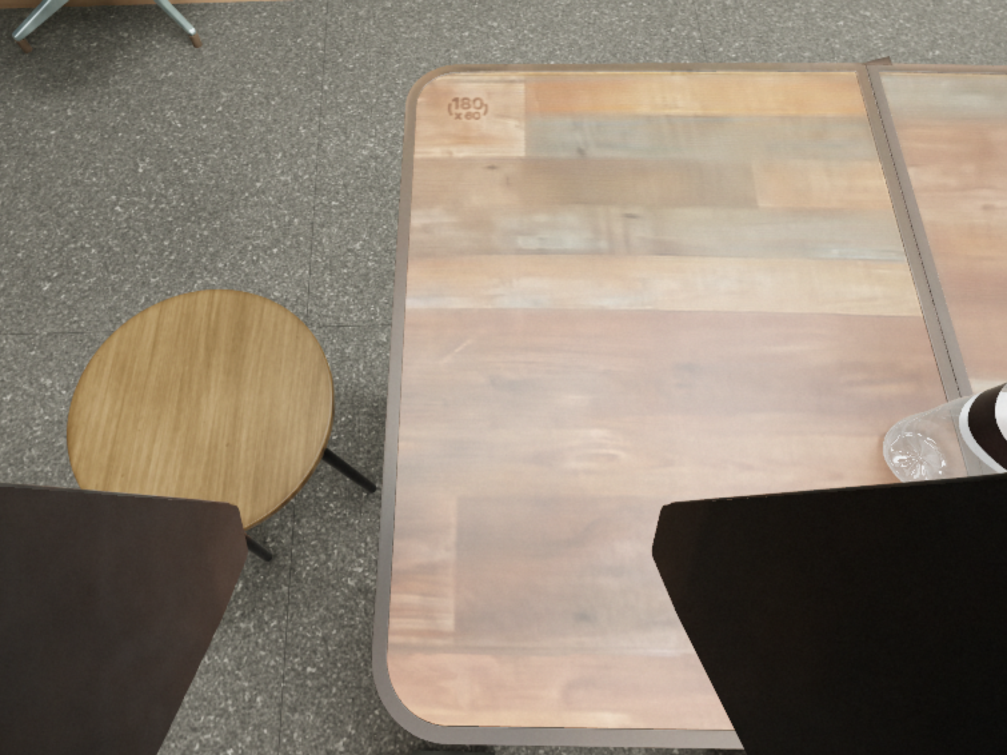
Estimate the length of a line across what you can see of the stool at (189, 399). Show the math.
Real size ≈ 37.6 cm
Edge pixels: (89, 360), (343, 460)
Apparent size = sqrt((343 - 89)^2 + (460 - 360)^2) = 273 px
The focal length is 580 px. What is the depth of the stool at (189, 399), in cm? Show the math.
Depth = focal length * real size / apparent size = 580 * 37.6 / 273 = 79.9 cm
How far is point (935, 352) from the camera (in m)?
0.474
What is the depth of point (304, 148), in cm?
142.6
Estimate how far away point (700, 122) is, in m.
0.558
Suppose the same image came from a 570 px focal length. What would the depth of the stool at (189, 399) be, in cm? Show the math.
Depth = focal length * real size / apparent size = 570 * 37.6 / 273 = 78.5 cm
